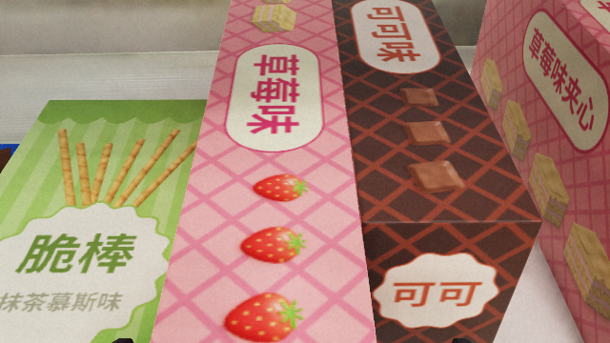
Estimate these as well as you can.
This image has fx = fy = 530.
in-hand camera vertical offset from the gripper axis to the spot at pixel [326, 110]	Up: 3.5 cm.
gripper-frame in-plane fingertip move to the spot at pixel [248, 154]	Left: 1.2 cm, up: 3.0 cm.
hand move to the spot at pixel [415, 84]	Right: 3.5 cm, up: 3.9 cm, forward: 7.2 cm.
side offset from the gripper to the spot at pixel [326, 110]	Right: 0.8 cm.
forward gap from the jaw tips along the tool axis to the spot at pixel [248, 154]	3.8 cm.
